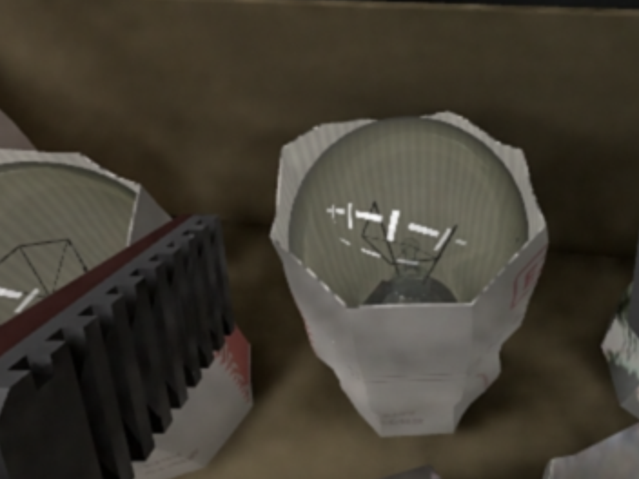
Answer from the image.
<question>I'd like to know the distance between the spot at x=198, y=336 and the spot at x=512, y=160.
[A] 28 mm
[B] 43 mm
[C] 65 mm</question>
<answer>C</answer>
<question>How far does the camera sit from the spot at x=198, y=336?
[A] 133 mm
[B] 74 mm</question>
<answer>B</answer>
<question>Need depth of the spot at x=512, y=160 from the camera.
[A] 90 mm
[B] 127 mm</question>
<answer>A</answer>
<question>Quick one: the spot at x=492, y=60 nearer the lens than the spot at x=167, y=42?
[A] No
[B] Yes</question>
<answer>B</answer>
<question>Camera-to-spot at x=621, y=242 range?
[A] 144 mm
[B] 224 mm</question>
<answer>A</answer>
